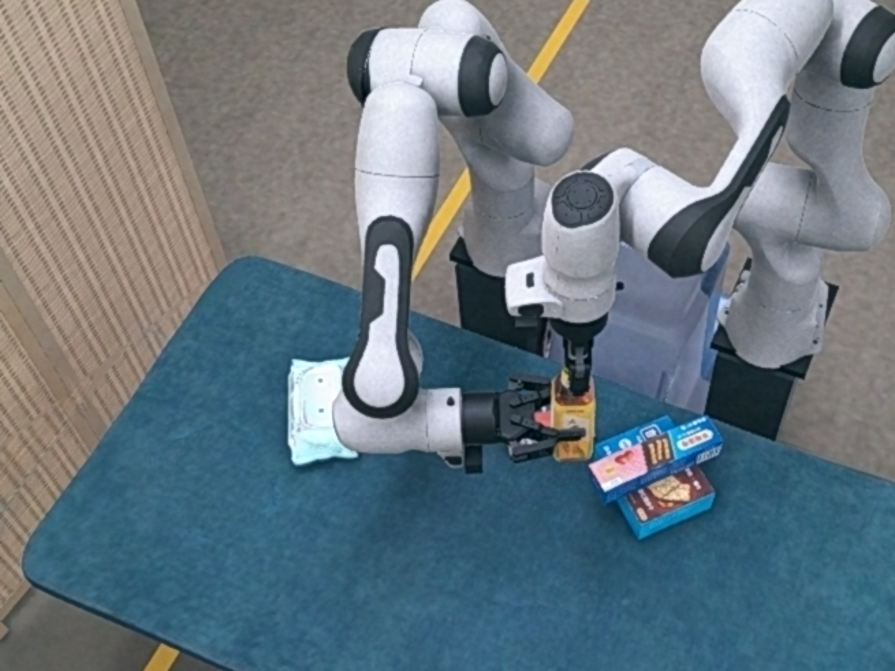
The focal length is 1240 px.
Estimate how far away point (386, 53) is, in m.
1.628
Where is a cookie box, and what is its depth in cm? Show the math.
Pixel: (649, 500)
Edge pixels: (627, 519), (709, 483)
Span in pixels = √((709 − 627)² + (519 − 483)²) = 90 px
Actual span ≈ 14.1 cm
Distance = focal length × actual span ÷ span in pixels = 1240 × 14.1 ÷ 90 = 194.3 cm
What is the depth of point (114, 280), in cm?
255.6
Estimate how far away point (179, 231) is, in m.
2.694
